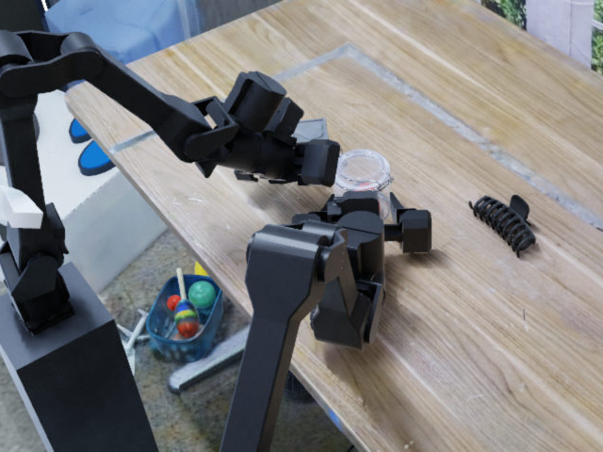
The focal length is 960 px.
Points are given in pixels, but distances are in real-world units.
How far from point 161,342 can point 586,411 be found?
1340 millimetres

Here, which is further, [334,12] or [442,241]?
[334,12]

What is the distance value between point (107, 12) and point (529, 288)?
177.3 centimetres

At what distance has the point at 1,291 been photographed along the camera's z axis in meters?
2.564

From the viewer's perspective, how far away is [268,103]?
4.026 feet

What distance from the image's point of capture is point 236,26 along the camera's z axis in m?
1.798

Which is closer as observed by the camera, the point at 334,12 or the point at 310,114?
the point at 310,114

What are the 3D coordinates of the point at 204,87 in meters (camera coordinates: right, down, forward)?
(-0.167, -0.240, 1.662)

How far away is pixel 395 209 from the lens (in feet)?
4.296

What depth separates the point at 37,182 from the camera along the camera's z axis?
1.155 meters

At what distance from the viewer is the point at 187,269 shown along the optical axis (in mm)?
2559

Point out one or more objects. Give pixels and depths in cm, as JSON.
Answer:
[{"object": "floor basket", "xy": [195, 324], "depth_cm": 227.6}]

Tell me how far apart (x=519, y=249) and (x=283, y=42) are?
671 mm

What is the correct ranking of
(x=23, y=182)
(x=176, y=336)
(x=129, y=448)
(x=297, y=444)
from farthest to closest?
1. (x=176, y=336)
2. (x=297, y=444)
3. (x=129, y=448)
4. (x=23, y=182)

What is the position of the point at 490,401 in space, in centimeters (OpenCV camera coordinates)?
(22.3, 20.7, 113.1)

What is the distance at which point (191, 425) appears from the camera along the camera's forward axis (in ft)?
7.187

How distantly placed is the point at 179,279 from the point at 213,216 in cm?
99.0

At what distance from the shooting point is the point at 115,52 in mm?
2622
